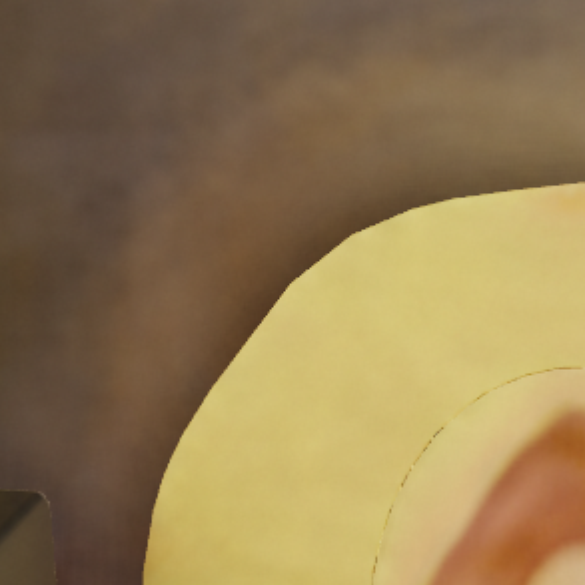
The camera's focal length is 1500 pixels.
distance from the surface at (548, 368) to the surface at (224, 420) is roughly 2.4 cm
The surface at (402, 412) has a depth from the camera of 10.9 cm.
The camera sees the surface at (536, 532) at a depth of 10.8 cm.
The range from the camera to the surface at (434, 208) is 11.0 cm.
